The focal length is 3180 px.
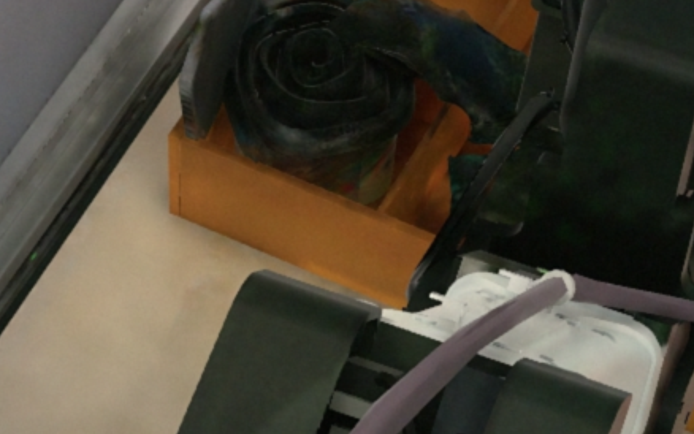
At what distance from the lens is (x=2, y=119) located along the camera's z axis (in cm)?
132.0

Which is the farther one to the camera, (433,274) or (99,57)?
(99,57)

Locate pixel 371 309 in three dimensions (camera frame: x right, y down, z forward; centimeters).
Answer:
(0.6, 2.1, 72.5)

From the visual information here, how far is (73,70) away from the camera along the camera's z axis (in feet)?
4.450

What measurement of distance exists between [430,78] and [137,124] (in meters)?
0.203

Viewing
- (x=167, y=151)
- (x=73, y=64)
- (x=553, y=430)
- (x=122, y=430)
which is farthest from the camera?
(x=73, y=64)

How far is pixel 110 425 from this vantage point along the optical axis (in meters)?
1.198

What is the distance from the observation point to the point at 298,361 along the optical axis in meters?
0.710

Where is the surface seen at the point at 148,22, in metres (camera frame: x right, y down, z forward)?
(-0.087, -0.085, 1.386)

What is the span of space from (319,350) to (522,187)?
19.68 inches

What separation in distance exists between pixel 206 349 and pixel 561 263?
0.291 metres

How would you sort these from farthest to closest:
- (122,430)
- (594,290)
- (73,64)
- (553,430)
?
(73,64)
(122,430)
(594,290)
(553,430)

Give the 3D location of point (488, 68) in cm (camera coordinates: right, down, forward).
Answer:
(5.4, -5.6, 121.3)

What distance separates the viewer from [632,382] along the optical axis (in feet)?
2.868

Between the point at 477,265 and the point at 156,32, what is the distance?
49.3 centimetres

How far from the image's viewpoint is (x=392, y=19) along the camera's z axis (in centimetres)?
122.7

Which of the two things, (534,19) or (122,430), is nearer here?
(122,430)

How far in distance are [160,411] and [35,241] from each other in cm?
13.7

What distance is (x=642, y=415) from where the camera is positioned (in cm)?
88.6

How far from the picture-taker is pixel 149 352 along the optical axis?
4.000ft

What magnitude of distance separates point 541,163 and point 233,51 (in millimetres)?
307

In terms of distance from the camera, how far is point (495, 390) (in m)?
0.725

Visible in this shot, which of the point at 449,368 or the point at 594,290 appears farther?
the point at 594,290
